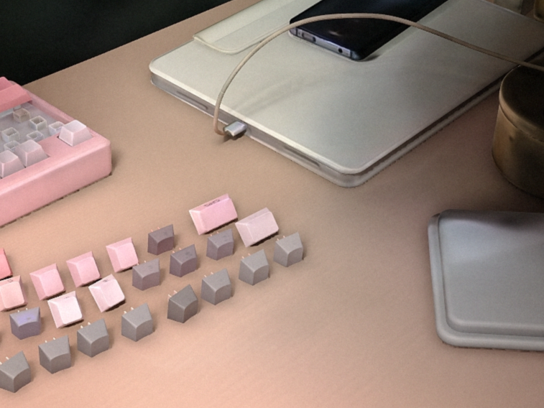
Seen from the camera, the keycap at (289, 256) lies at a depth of 29 inches.
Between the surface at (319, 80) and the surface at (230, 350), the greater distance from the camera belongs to the surface at (319, 80).
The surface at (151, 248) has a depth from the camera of 30 inches.
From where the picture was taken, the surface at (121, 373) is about 27 inches away.
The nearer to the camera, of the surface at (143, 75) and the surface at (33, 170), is the surface at (33, 170).
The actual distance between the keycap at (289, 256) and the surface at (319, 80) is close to 8 inches.
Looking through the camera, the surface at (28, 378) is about 26 inches away.
